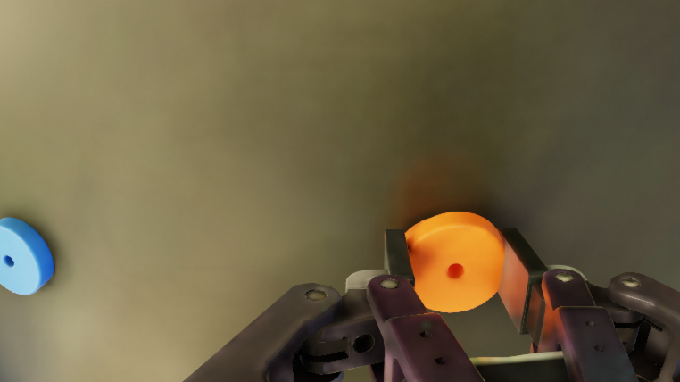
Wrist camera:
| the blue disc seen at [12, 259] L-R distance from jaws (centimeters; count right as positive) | -19 |
